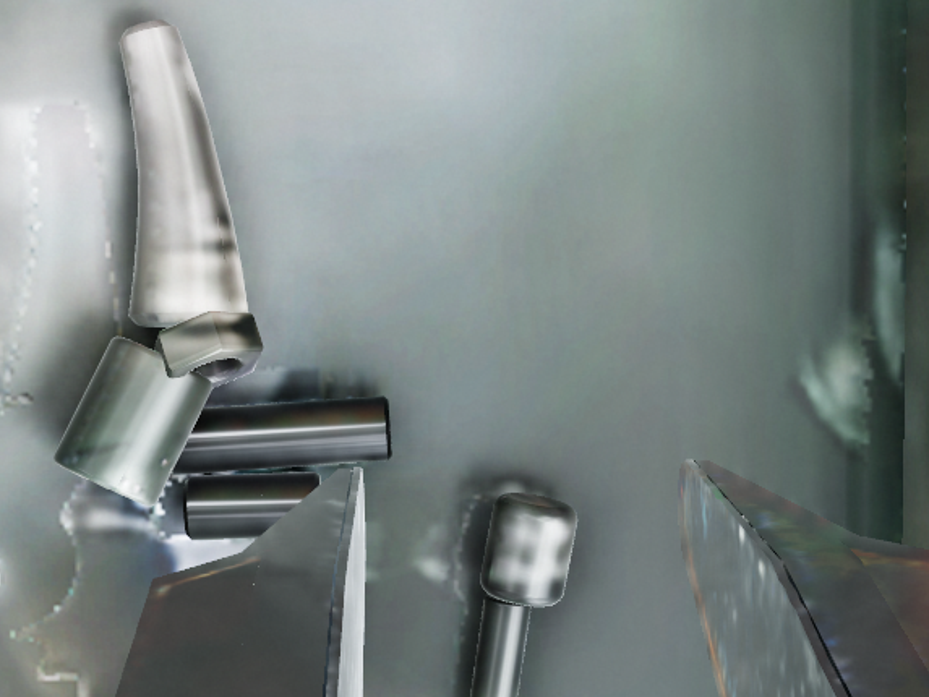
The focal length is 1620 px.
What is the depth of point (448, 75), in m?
0.22
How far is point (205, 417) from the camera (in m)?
0.22
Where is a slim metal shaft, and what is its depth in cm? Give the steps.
Pixel: (302, 441)
Endpoints: (186, 441), (390, 427)
Size in pixels = √((390 − 186)² + (441 − 427)²) = 204 px
Actual size ≈ 2.8 cm
Depth = focal length × actual size / size in pixels = 1620 × 2.8 / 204 = 22.2 cm
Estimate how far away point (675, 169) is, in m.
0.23
